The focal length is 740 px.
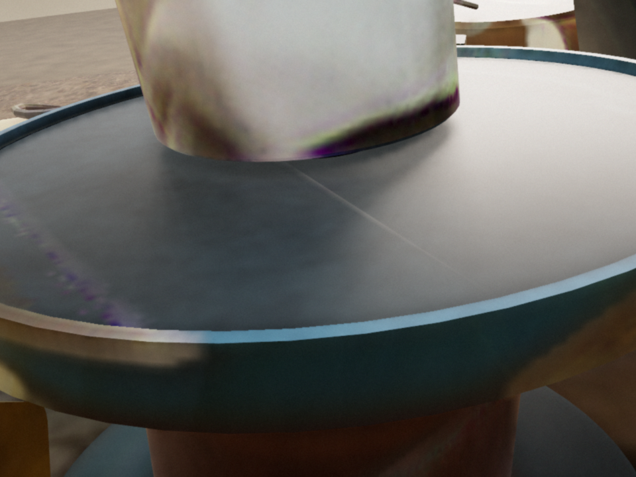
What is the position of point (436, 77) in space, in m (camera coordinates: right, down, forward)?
(0.018, -0.024, 0.111)

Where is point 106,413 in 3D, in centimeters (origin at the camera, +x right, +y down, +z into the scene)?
(-2.0, 1.7, 7.1)

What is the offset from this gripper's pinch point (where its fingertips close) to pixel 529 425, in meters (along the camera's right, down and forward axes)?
(0.046, 0.017, 0.079)

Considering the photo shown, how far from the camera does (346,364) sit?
0.07m

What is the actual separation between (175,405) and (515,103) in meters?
0.09

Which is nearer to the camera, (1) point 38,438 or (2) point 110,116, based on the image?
(1) point 38,438

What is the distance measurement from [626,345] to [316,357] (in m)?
0.03

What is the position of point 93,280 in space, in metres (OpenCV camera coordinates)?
(-0.025, 0.005, 0.083)

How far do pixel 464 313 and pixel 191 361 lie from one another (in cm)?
2.4

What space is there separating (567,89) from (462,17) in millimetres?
282

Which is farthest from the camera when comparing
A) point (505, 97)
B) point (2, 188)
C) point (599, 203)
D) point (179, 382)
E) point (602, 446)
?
point (602, 446)

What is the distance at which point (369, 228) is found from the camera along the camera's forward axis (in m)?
0.09

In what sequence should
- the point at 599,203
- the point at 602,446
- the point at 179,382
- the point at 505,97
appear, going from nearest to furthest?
the point at 179,382, the point at 599,203, the point at 505,97, the point at 602,446

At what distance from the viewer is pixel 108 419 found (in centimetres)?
7.1

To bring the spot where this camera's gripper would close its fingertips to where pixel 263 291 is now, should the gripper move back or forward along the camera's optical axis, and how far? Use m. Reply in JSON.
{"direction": "back", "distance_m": 0.020}

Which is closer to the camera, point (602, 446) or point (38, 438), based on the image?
point (38, 438)

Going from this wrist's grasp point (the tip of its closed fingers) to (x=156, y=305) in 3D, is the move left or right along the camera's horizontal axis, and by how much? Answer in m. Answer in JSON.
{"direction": "left", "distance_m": 0.020}

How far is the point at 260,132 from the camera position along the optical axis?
0.10 metres

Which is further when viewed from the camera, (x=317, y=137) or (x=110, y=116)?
(x=110, y=116)

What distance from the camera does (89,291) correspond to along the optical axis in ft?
0.26

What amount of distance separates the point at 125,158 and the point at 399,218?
0.181 ft

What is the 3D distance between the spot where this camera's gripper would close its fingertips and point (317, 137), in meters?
0.04

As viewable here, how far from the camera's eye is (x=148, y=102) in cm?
11.7

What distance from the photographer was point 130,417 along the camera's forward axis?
0.231 feet

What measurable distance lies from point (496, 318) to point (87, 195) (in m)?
0.07

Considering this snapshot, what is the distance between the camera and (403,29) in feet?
0.34

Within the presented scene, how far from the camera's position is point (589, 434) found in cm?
17.1
